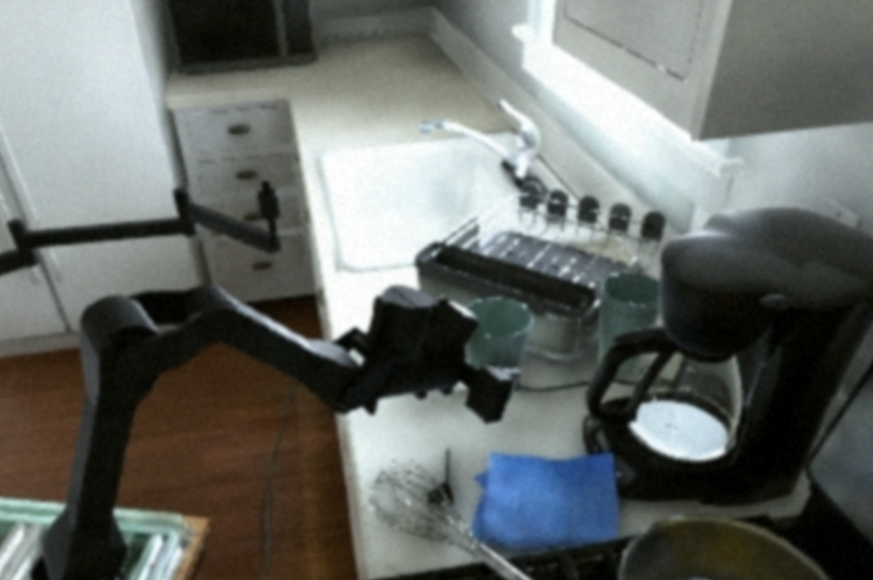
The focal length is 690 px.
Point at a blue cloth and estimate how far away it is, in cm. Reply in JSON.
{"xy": [560, 512], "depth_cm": 87.0}
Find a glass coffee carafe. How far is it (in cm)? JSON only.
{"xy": [675, 413], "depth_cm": 84.7}
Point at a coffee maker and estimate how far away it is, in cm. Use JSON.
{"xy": [753, 279], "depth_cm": 71.1}
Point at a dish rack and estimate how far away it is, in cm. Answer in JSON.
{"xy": [558, 347], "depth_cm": 105.8}
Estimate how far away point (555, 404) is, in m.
1.034
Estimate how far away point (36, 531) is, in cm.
100.6
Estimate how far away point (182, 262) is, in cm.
254.9
